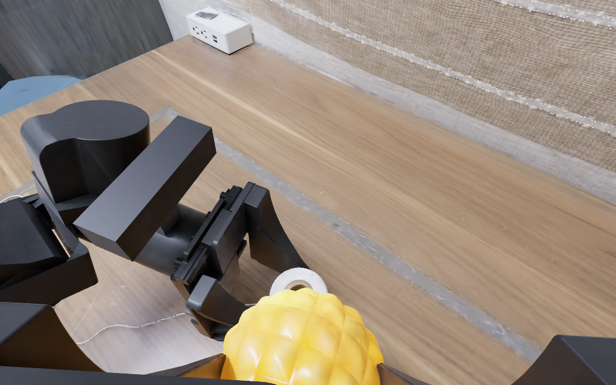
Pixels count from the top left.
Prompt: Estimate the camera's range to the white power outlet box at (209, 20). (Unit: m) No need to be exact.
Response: 0.69 meters

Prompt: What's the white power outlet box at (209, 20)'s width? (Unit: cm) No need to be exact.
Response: 8 centimeters

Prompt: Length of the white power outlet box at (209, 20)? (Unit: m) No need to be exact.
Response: 0.16 meters

